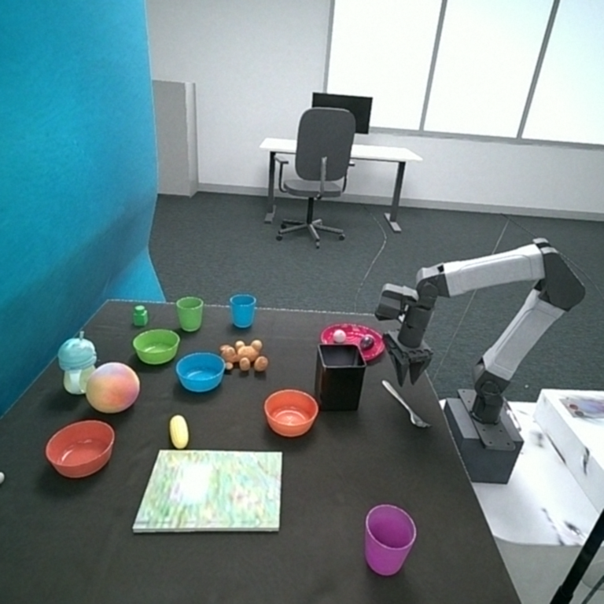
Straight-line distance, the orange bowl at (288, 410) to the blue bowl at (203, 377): 9.7 inches.
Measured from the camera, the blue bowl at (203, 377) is 43.3 inches away.
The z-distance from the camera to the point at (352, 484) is 32.9 inches.
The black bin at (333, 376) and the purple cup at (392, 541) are 13.8 inches apart.
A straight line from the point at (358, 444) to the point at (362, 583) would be 11.6 inches long.
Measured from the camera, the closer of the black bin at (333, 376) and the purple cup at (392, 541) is the purple cup.
